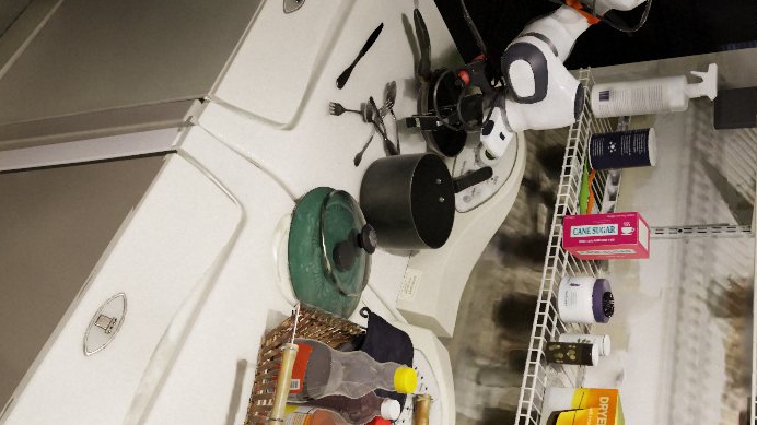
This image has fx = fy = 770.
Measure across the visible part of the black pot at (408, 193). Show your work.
True size ≈ 19.1 cm
Opposite edges: (426, 152), (426, 248)
Size in the image = 248 - 152 = 96 px
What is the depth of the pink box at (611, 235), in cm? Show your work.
True size ≈ 18.0 cm
Opposite edges: (562, 237), (649, 235)
Size in the image = √((649 - 562)² + (237 - 235)²) = 87 px
Depth = focal length · true size / size in the image = 770 · 18.0 / 87 = 159.3 cm
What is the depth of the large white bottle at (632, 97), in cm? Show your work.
True size ≈ 21.2 cm
Opposite edges: (589, 101), (688, 92)
Size in the image = √((688 - 589)² + (101 - 92)²) = 99 px
Depth = focal length · true size / size in the image = 770 · 21.2 / 99 = 164.9 cm
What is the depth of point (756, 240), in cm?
133.5
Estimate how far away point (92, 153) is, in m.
1.259
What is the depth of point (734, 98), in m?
1.933
